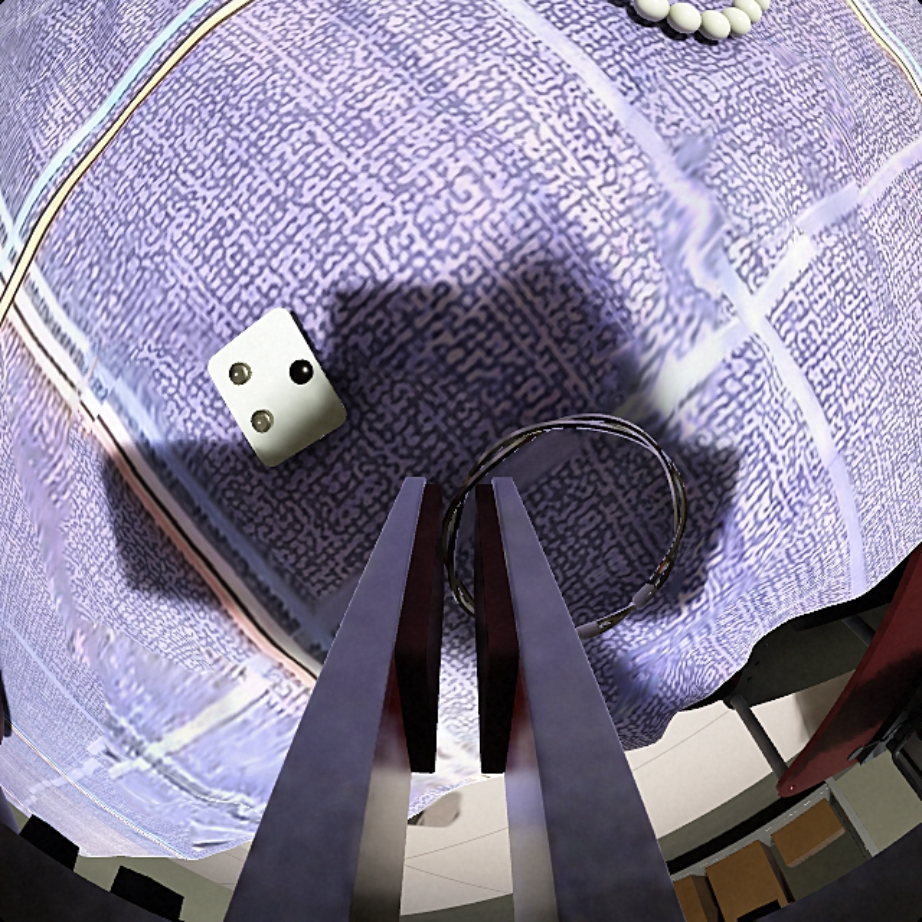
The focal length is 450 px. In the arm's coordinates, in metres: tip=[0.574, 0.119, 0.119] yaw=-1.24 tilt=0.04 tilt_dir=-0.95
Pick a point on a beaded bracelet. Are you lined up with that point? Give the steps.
Beaded bracelet: at (690, 20)
Going straight down, the gripper lands at: (455, 487)
Gap right in the picture ≈ 0.059 m
Gap up in the picture ≈ 0.126 m
Picture right, in the arm's axes = (cos(yaw), sin(yaw)) = (cos(-1.24), sin(-1.24)) = (0.325, -0.946)
Picture up, in the arm's axes = (-sin(yaw), cos(yaw)) = (0.946, 0.325)
Move = gap right · picture right + gap up · picture up = 0.059 · (0.325, -0.946) + 0.126 · (0.946, 0.325) = (0.138, -0.015) m
New position = tip + move = (0.574, 0.119) + (0.138, -0.015) = (0.712, 0.104) m
Length of the move = √(0.138² + (-0.015)²) = 0.139 m
Lined up (within 0.02 m)? 0.139 ≥ 0.02, so no
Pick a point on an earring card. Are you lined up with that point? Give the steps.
Earring card: at (274, 383)
Going straight down, the gripper lands at: (455, 487)
Gap right in the picture ≈ -0.041 m
Gap up in the picture ≈ 0.027 m
Picture right, in the arm's axes = (cos(yaw), sin(yaw)) = (cos(-1.24), sin(-1.24)) = (0.325, -0.946)
Picture up, in the arm's axes = (-sin(yaw), cos(yaw)) = (0.946, 0.325)
Move = gap right · picture right + gap up · picture up = -0.041 · (0.325, -0.946) + 0.027 · (0.946, 0.325) = (0.012, 0.048) m
New position = tip + move = (0.574, 0.119) + (0.012, 0.048) = (0.586, 0.167) m
Length of the move = √(0.012² + 0.048²) = 0.049 m
Lined up (within 0.02 m)? 0.049 ≥ 0.02, so no
